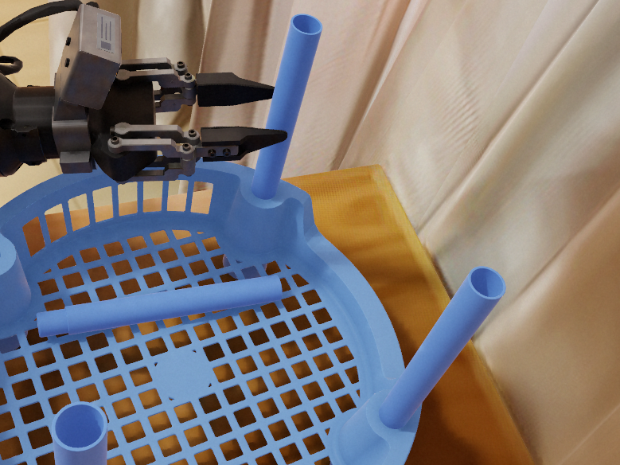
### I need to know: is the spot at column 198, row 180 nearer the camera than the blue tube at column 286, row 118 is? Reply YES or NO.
NO

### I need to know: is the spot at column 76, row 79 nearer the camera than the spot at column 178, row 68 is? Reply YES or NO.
YES

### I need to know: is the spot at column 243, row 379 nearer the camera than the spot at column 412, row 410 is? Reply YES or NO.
NO

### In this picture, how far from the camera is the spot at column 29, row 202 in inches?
22.2 inches

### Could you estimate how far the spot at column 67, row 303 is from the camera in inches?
23.0 inches

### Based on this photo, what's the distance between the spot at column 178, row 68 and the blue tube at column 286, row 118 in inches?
3.4 inches

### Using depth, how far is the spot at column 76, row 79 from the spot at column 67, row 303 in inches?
7.4 inches

